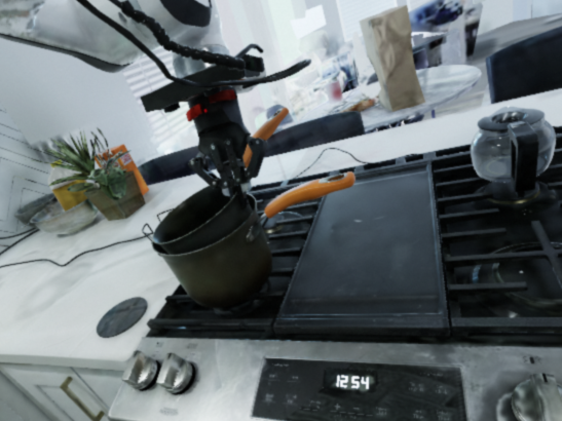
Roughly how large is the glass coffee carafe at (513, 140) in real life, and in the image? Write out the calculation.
Real span ≈ 12.6 cm
Edges: (501, 181), (524, 108)
Apparent span = √((524 − 501)² + (181 − 108)²) = 77 px
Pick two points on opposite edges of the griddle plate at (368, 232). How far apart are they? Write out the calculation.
Real span ≈ 23.2 cm
Edges: (297, 264), (440, 248)
Apparent span = √((440 − 297)² + (264 − 248)²) = 144 px
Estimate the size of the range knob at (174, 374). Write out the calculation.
Real span ≈ 4.5 cm
Edges: (161, 367), (188, 381)
Apparent span = √((188 − 161)² + (381 − 367)²) = 30 px
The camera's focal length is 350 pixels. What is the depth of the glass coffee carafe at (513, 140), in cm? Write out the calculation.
Distance from the camera = focal length × real span ÷ apparent span = 350 × 12.6 ÷ 77 = 57.3 cm
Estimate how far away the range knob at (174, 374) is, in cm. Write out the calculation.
Distance from the camera = focal length × real span ÷ apparent span = 350 × 4.5 ÷ 30 = 52.5 cm
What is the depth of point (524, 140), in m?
0.520
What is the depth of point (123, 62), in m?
0.481
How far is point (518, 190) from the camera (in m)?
0.560
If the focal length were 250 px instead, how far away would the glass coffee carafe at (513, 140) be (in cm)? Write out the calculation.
Distance from the camera = focal length × real span ÷ apparent span = 250 × 12.6 ÷ 77 = 40.9 cm
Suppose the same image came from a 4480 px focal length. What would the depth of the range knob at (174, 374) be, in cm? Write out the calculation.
Distance from the camera = focal length × real span ÷ apparent span = 4480 × 4.5 ÷ 30 = 672.0 cm
